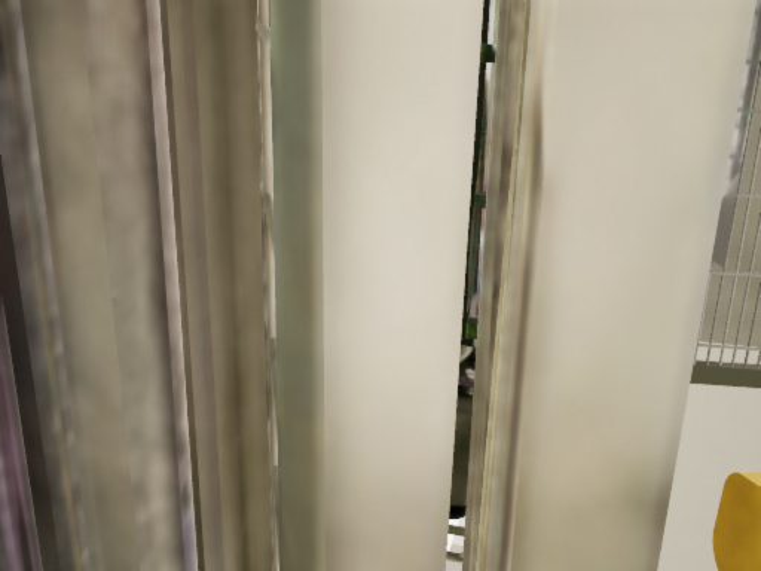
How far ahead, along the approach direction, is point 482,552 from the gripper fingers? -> ~16.3 centimetres.
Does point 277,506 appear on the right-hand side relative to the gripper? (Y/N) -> N.
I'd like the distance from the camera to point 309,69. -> ~7.5 centimetres.
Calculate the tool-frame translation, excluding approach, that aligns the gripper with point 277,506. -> 2.2 centimetres left, 12.7 centimetres down.
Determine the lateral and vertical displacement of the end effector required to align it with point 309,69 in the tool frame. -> 0.2 centimetres left, 5.5 centimetres up.
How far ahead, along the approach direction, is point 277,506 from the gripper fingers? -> ~13.6 centimetres.
